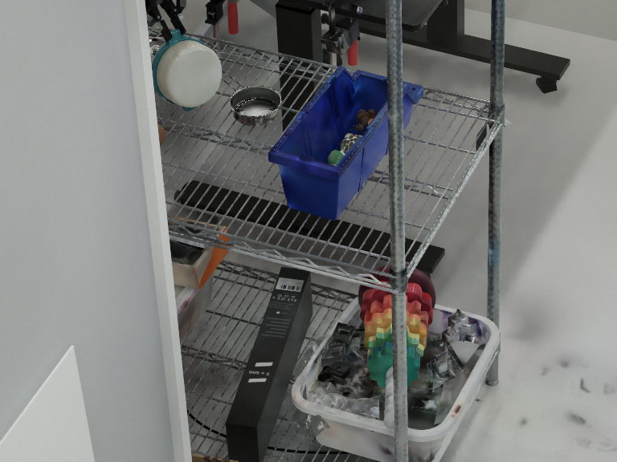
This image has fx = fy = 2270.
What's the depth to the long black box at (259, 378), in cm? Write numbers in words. Four hundred forty centimetres
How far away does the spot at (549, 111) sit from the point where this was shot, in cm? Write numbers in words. Five hundred forty-two centimetres
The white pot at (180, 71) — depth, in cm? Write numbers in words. Four hundred fifteen centimetres
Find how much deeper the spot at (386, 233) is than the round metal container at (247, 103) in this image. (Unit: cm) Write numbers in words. Sixty-eight centimetres
